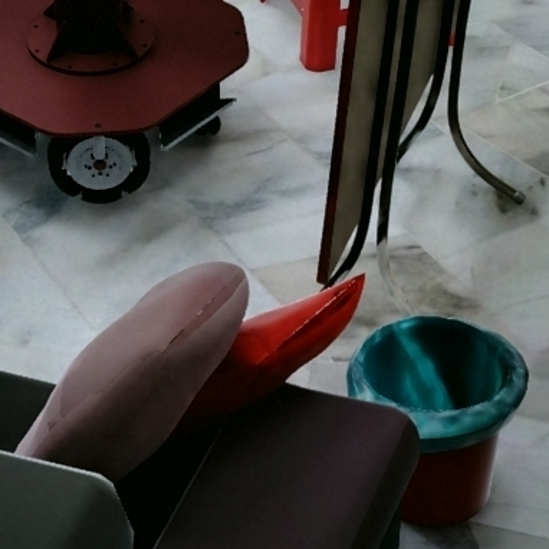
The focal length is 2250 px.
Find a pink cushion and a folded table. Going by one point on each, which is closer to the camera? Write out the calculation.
Pink cushion: at (151, 371), depth ≈ 294.8 cm
Folded table: at (383, 105), depth ≈ 386.8 cm
Depths: 294.8 < 386.8
Closer to the camera: pink cushion
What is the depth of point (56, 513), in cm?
261.6
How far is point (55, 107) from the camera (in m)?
4.273
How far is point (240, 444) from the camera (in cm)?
311.9
